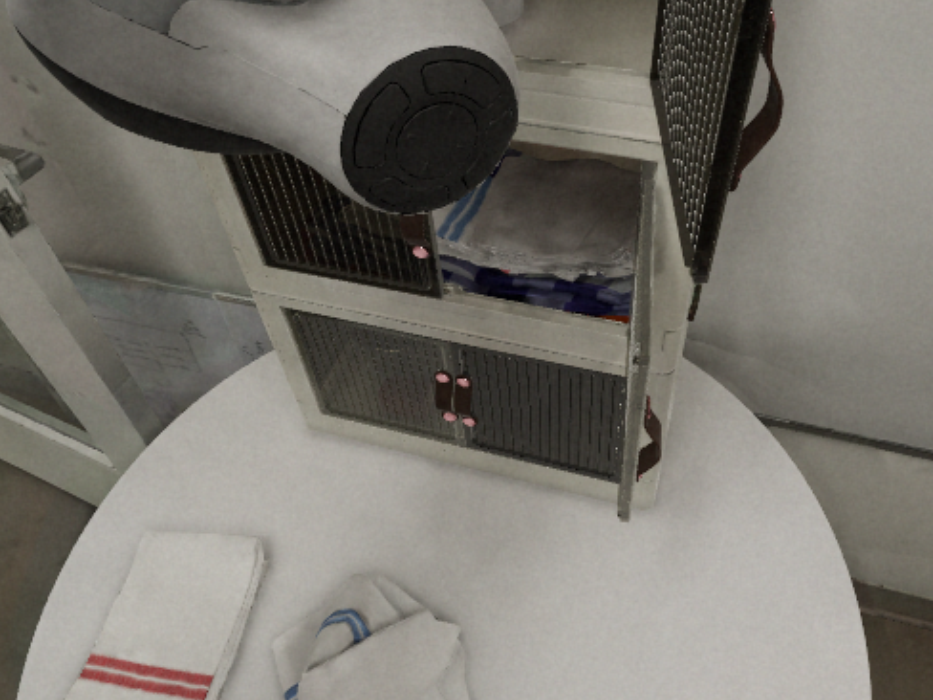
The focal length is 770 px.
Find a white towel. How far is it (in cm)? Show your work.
Pixel: (400, 647)
Edge pixels: (275, 660), (464, 660)
Size in the image = 464 - 275 = 189 px
Physical size: about 20.2 cm
Depth = focal length * physical size / size in the image = 770 * 20.2 / 189 = 82.3 cm
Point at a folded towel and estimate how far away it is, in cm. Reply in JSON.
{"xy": [568, 276], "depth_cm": 76.2}
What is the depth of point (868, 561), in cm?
145.6
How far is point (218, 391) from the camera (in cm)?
108.0
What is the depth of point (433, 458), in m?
0.99
